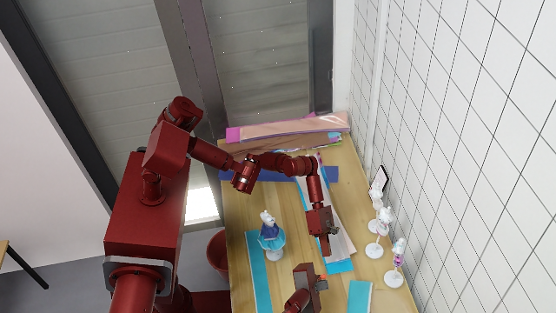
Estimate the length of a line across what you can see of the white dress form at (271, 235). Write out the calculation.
Actual size ≈ 9.2 cm
Endpoints: (259, 242), (282, 229)
Size in the image = √((282 − 259)² + (242 − 229)²) = 26 px
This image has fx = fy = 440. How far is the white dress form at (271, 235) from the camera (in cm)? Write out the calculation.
Depth = focal length × actual size ÷ size in the image = 440 × 9.2 ÷ 26 = 155.7 cm
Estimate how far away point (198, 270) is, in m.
2.42
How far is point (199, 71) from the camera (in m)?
1.82
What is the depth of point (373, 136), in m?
1.69
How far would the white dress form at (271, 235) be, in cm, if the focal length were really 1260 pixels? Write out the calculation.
Depth = focal length × actual size ÷ size in the image = 1260 × 9.2 ÷ 26 = 445.8 cm
